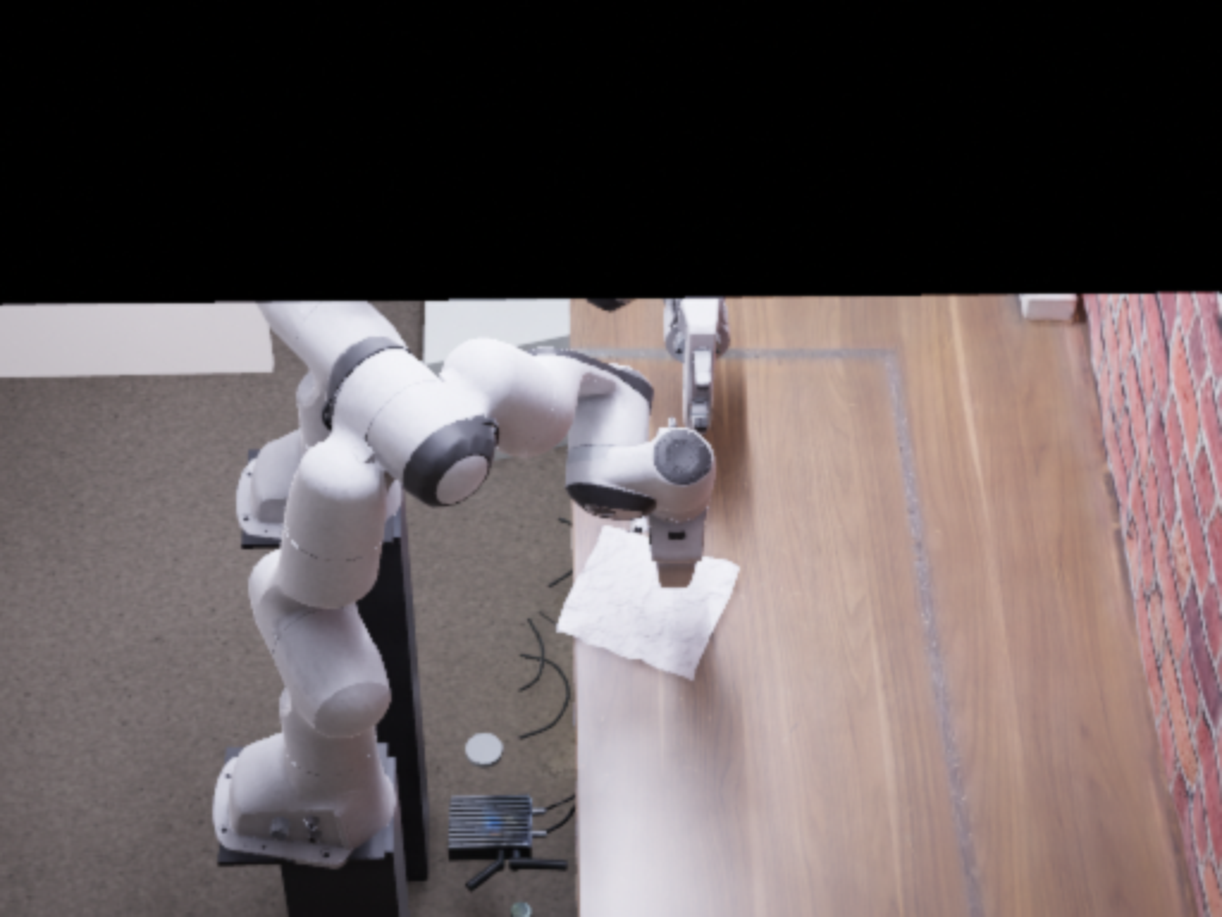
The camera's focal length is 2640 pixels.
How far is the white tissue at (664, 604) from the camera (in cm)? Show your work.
Physical size ≈ 19.6 cm
Edge pixels: (579, 575), (715, 622)
Apparent size = √((715 − 579)² + (622 − 575)²) = 144 px
Distance = focal length × physical size ÷ apparent size = 2640 × 19.6 ÷ 144 = 359.3 cm
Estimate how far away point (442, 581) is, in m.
4.628
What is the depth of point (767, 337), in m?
3.821
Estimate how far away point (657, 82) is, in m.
1.770
